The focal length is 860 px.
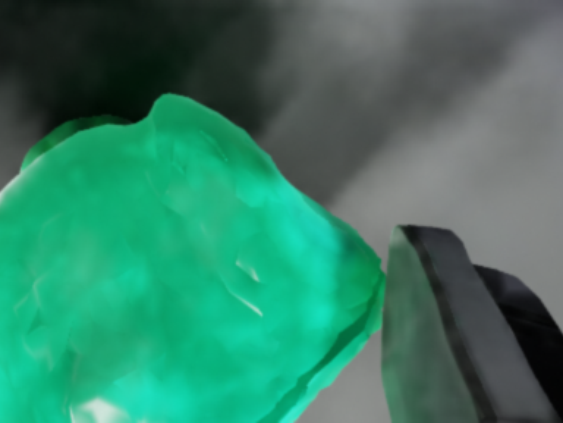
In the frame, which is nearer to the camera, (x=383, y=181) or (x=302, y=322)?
(x=302, y=322)

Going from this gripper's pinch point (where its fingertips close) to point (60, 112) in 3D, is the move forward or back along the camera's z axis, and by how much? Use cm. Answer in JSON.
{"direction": "forward", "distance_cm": 2.6}

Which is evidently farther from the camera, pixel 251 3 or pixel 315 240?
pixel 251 3

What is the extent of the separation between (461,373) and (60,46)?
8.3cm

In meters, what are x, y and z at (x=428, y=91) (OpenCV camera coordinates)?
(0.023, -0.018, 0.133)

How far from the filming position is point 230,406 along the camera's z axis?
0.092 meters

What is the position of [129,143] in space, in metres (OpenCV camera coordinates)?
(-0.016, -0.007, 0.093)

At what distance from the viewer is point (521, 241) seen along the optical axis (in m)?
0.145

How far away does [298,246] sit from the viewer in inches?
3.90

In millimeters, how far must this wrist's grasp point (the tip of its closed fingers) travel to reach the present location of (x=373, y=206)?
47

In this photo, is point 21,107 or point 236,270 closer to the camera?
point 236,270

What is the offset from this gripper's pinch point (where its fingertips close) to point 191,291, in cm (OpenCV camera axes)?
(0.5, -0.1, -1.6)

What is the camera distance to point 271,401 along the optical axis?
0.096 meters

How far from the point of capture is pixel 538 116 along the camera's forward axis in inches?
5.35

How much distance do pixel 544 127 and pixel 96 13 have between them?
0.071 meters

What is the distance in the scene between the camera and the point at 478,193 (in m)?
0.141

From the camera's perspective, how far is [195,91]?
0.131 m

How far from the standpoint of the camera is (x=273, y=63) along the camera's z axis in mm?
130

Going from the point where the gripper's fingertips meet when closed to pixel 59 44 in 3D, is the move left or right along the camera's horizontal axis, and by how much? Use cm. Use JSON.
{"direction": "left", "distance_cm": 1.9}

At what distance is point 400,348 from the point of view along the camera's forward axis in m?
0.094

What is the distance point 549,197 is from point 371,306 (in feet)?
0.167

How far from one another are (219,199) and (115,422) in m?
0.025

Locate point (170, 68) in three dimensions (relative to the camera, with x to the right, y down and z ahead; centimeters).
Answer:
(-1.7, -2.2, 12.9)
